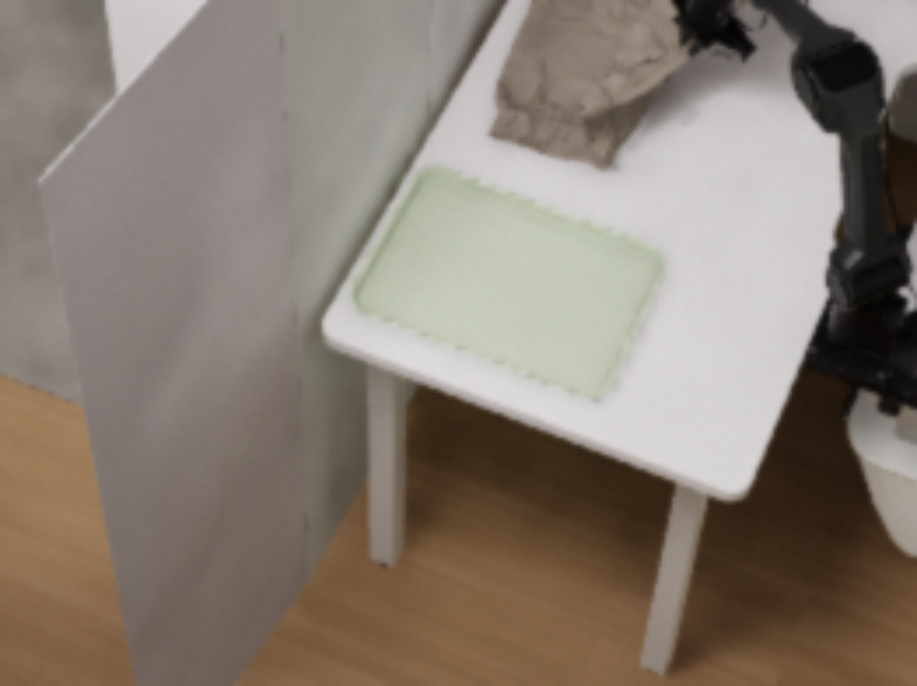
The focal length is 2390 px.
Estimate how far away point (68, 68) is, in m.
4.163
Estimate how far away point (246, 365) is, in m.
2.959
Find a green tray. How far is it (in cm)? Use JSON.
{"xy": [467, 232], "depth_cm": 320.9}
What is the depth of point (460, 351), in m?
3.096
